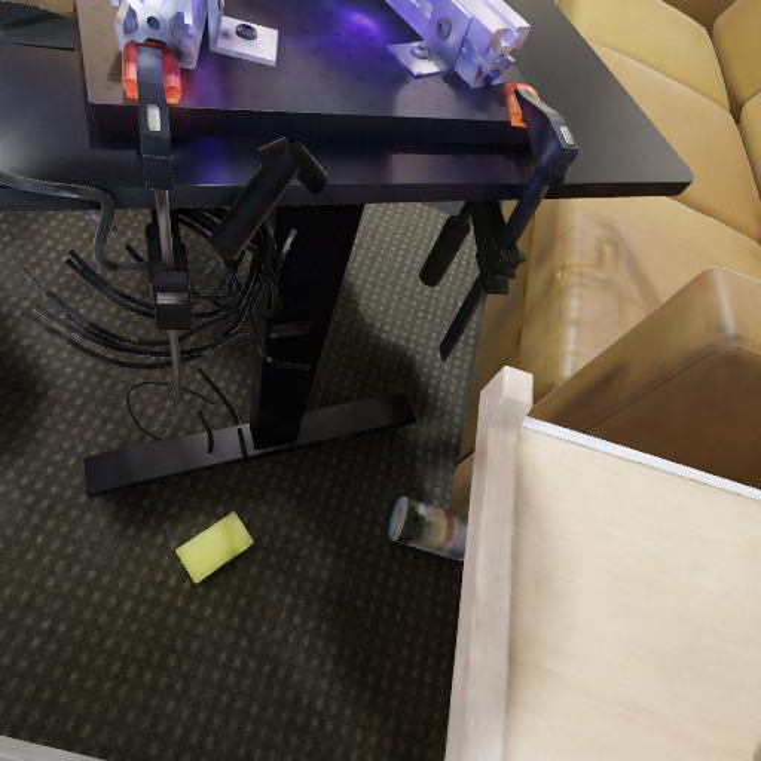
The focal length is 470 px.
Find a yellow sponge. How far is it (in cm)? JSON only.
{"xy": [198, 555], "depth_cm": 82.0}
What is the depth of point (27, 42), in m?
0.277
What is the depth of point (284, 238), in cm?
42.0
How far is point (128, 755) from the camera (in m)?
0.694
